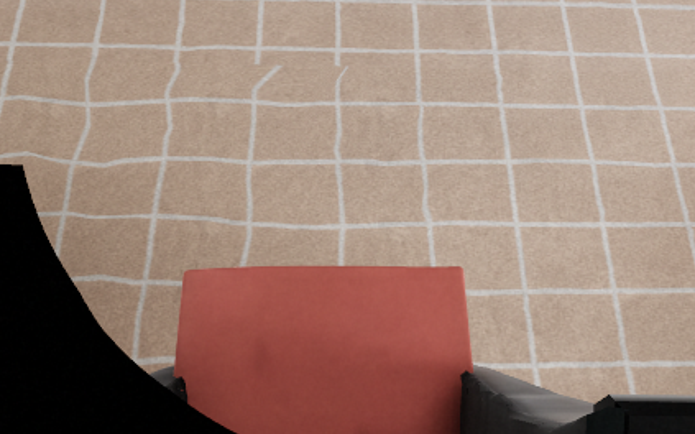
Where along the depth axis is pixel x=644, y=7, counting from the camera?
48 cm

Where along the depth axis is pixel x=648, y=4, counting from the camera?
49 cm

Where along the depth axis is pixel x=275, y=156, counting from the camera?
42 cm

Where along the depth axis is pixel x=401, y=158, counting from the camera?
43 cm

Where along the depth axis is pixel x=74, y=125, counting from the camera?
43 cm

Where along the depth axis is pixel x=677, y=102, counting from the camera?
45 cm

How far away does pixel x=188, y=280 sit from the point where this was shot?
9 cm

